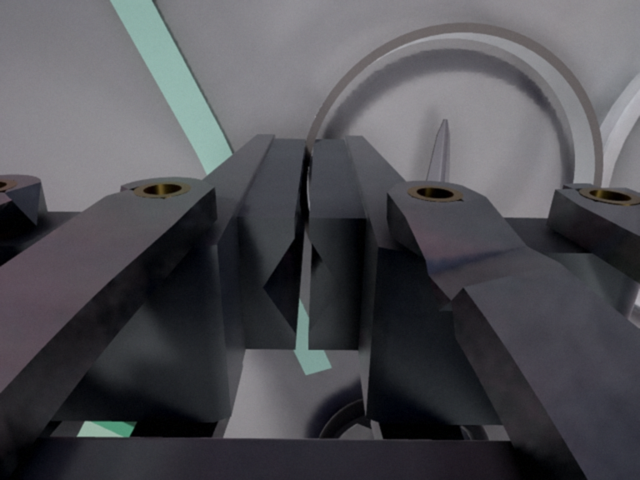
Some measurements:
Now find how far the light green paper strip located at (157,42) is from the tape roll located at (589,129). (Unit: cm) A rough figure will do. I'd say 11 cm.
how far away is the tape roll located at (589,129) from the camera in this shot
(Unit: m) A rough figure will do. Approximately 0.10 m.
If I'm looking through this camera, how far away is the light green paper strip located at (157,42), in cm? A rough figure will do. 11 cm or so.
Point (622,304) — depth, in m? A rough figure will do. Close to 0.05 m.
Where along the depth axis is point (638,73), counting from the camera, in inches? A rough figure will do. Around 5 in.
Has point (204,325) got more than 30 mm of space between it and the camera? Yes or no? Yes.
